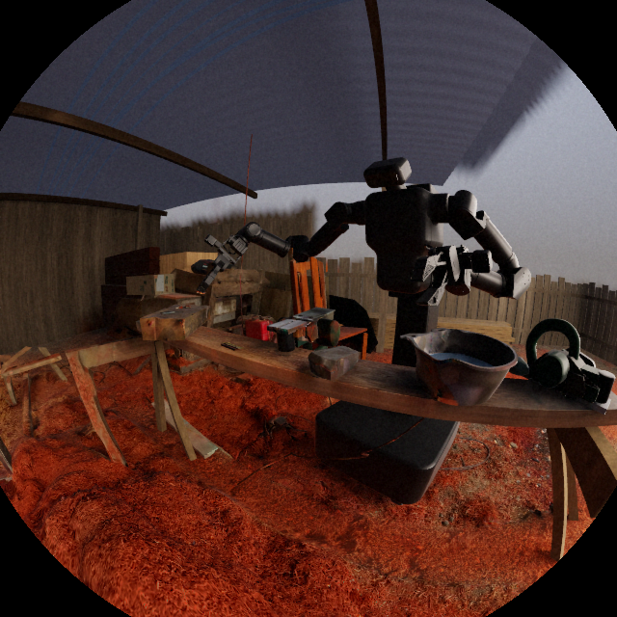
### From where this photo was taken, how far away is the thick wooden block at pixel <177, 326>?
roughly 74.5 cm

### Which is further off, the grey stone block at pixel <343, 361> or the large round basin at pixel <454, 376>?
the grey stone block

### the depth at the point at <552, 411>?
roughly 28.5 cm

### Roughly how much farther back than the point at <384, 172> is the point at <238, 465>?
roughly 36.0 cm

